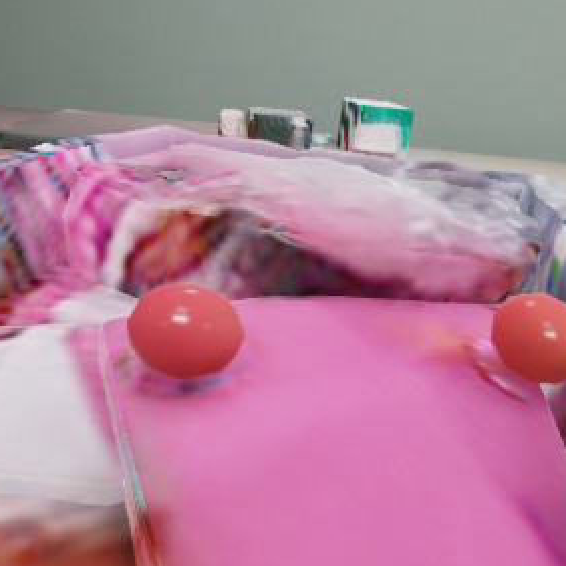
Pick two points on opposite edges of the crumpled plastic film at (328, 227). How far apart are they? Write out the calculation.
True size ~ 21.2 cm
Edge pixels: (62, 216), (539, 236)
Apparent size = sqrt((539 - 62)**2 + (236 - 216)**2) = 477 px
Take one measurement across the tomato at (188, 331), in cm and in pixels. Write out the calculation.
True size ~ 2.7 cm
Edge pixels: (136, 306), (235, 355)
Apparent size = sqrt((235 - 136)**2 + (355 - 306)**2) = 110 px
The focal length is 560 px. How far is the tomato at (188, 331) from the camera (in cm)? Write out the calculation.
Distance from the camera = focal length * true size / apparent size = 560 * 2.7 / 110 = 13.7 cm
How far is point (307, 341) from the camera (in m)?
0.167
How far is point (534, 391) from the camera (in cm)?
15.9
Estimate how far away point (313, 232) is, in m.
0.210
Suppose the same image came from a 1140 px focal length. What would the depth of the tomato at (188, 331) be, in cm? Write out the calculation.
Distance from the camera = focal length * true size / apparent size = 1140 * 2.7 / 110 = 28.0 cm
